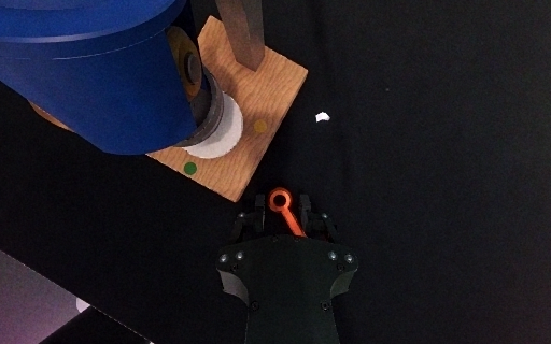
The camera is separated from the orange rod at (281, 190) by 18.8 cm.
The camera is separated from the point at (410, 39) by 20.0 cm.
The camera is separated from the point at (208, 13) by 19.7 cm.
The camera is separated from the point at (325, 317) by 8.9 cm.
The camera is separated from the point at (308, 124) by 20.0 cm.
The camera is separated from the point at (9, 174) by 19.7 cm.
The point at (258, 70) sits 18.0 cm from the camera.
